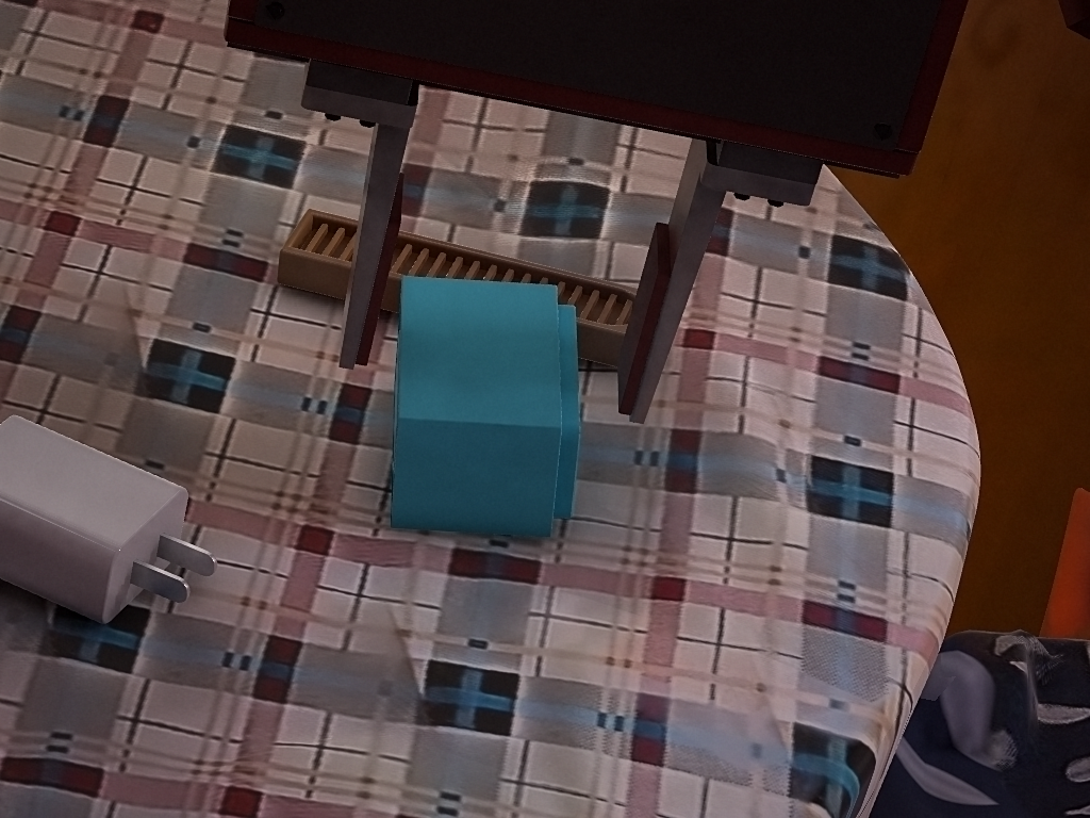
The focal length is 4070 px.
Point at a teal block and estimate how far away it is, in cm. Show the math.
Position in the image: (451, 460)
Endpoints: (394, 401), (579, 412)
Size in pixels = sqrt((579 - 394)^2 + (412 - 401)^2) = 185 px
Physical size: about 4.4 cm
Depth = focal length * physical size / size in pixels = 4070 * 4.4 / 185 = 96.8 cm
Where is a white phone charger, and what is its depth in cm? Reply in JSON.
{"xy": [85, 543], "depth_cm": 90.4}
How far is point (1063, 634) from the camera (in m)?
1.164
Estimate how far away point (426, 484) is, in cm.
96.2
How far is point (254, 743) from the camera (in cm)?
88.5
